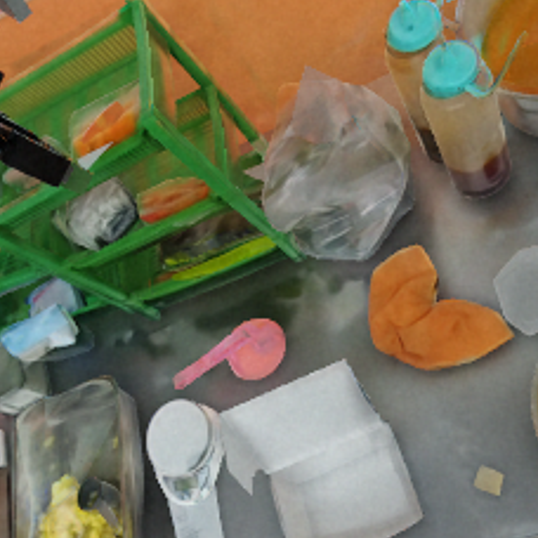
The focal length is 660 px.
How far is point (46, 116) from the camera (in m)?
0.863
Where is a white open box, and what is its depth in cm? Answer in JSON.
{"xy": [374, 499], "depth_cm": 85.5}
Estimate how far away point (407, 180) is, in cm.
90.4
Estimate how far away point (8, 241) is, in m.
0.830
